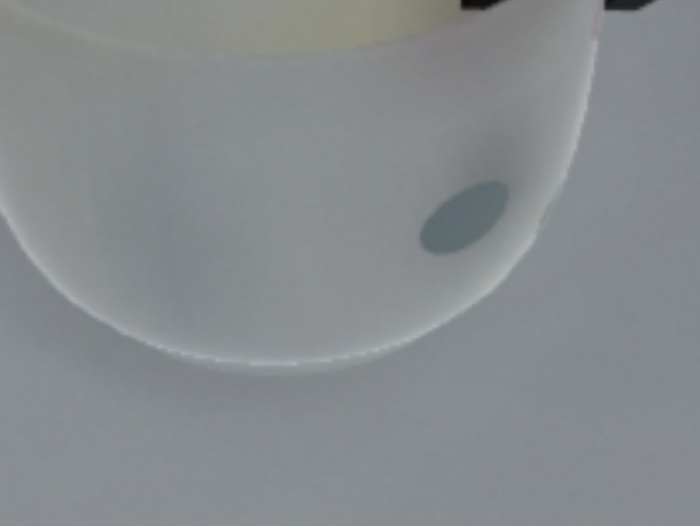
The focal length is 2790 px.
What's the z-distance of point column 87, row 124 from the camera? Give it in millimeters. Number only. 389
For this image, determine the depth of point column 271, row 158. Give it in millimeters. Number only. 385
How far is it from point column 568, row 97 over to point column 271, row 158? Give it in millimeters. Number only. 51
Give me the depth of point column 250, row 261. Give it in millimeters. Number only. 397
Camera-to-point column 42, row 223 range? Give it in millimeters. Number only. 411
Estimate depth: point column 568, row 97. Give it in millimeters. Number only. 410
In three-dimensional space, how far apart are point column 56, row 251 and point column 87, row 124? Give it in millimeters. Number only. 31
